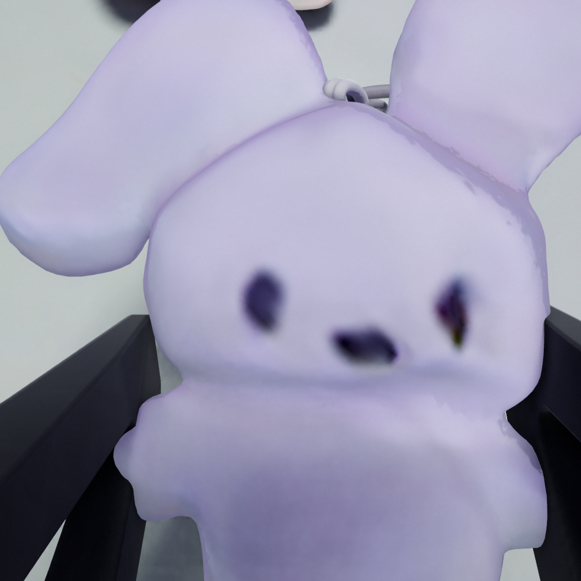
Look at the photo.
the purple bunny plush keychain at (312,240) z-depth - 0.074m
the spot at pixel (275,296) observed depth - 0.077m
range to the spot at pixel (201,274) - 0.079m
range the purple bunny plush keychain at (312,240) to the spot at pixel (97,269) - 0.031m
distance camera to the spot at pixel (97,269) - 0.091m
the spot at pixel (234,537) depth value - 0.083m
